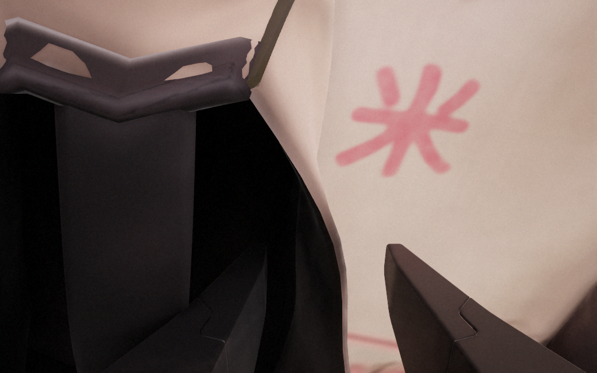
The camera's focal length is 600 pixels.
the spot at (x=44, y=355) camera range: 32 cm.
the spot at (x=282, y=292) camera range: 28 cm.
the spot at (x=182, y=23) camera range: 14 cm.
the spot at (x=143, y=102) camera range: 10 cm.
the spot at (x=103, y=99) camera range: 10 cm.
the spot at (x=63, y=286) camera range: 27 cm.
